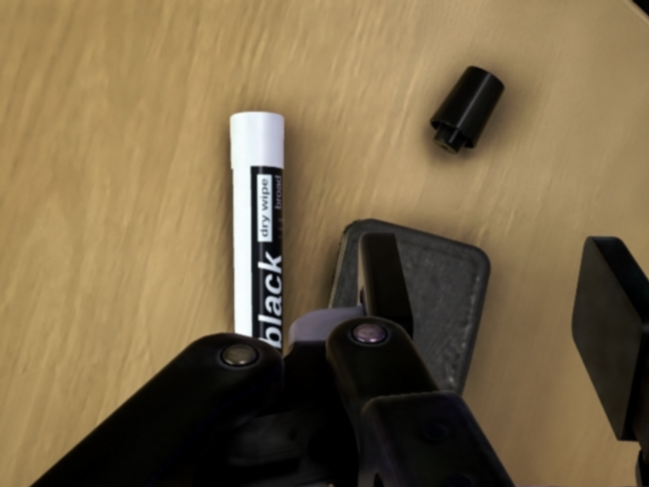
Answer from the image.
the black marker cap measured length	3.0 cm.
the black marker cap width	1.7 cm.
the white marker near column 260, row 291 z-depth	29.0 cm.
